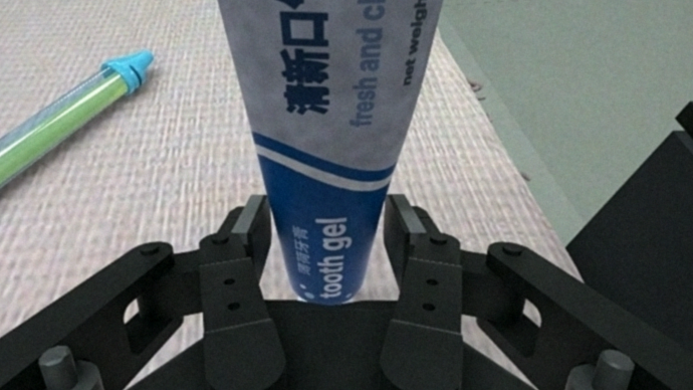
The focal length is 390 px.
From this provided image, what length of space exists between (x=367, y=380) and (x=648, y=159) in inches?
15.81

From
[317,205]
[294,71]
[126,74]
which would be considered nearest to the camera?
[294,71]

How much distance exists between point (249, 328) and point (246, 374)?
0.010 metres

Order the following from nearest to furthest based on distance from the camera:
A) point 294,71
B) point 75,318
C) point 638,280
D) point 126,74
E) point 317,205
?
point 75,318
point 294,71
point 317,205
point 126,74
point 638,280

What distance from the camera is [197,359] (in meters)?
0.070

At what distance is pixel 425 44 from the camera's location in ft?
0.316

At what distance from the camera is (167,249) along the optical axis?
4.13 inches

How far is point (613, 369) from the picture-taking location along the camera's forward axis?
7.3cm

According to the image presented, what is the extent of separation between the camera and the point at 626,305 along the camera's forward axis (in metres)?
0.393

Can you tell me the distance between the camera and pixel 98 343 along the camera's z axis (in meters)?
0.081

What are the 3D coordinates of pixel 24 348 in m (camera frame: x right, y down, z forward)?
(-0.061, 0.029, 0.068)

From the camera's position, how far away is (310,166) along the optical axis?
4.65 inches

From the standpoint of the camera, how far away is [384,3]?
87 millimetres

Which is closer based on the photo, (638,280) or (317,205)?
(317,205)

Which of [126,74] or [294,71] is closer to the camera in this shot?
[294,71]

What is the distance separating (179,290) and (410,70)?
8.5cm

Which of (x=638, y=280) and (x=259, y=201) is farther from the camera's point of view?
(x=638, y=280)

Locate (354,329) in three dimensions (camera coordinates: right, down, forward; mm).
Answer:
(1, 27, 79)

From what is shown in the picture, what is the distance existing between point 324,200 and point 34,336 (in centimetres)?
8.2

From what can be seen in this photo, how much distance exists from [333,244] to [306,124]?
0.055 m

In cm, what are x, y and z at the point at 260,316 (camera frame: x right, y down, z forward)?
(-1.7, 2.3, 7.3)

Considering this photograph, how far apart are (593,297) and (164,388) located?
90 mm

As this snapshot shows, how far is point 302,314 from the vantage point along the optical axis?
8.3 cm
